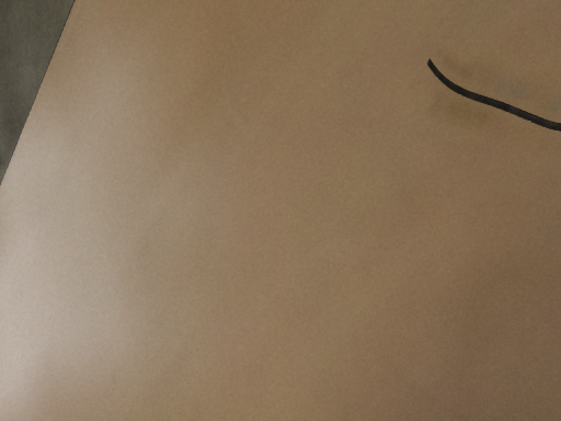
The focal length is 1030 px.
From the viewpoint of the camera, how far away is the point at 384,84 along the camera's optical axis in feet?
1.527

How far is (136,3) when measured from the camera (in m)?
0.691

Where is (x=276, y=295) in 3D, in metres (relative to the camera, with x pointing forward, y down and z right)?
(0.540, 0.045, -0.002)

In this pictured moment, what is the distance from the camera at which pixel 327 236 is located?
501 millimetres

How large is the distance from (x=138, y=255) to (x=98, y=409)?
14.2 centimetres

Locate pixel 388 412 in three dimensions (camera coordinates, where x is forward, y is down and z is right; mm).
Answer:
(459, 90, 48)

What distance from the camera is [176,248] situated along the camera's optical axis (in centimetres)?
64.1

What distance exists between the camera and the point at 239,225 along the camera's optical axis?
0.574 metres

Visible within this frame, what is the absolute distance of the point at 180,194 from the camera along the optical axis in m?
0.636

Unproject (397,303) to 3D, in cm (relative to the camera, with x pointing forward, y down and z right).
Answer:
(45.5, 4.1, 5.1)

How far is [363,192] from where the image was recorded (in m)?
0.477

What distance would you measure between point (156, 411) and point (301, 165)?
23.3 cm

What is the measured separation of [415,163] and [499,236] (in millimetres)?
58

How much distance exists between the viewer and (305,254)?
517 mm

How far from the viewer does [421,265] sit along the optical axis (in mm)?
442
